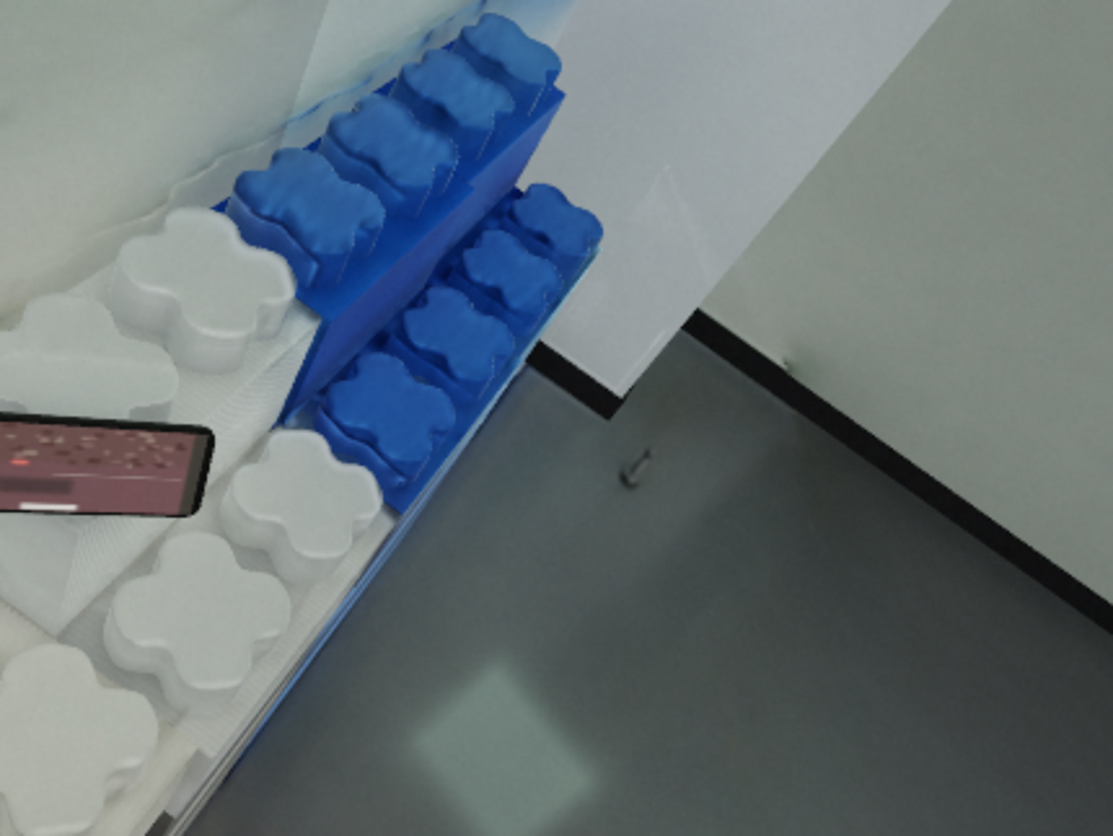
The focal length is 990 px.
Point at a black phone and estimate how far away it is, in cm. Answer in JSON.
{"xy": [47, 464], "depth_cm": 62.0}
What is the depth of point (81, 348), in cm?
67.7
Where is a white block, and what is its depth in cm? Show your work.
Position in the image: (198, 588)
Edge pixels: (150, 550), (294, 662)
Apparent size = √((294 − 150)² + (662 − 550)²) = 182 px
Real size ≈ 15.3 cm
Distance = focal length × real size ÷ apparent size = 990 × 15.3 ÷ 182 = 83.2 cm
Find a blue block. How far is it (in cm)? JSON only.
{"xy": [394, 205], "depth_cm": 96.3}
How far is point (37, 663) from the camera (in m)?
0.69
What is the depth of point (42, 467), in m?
0.62
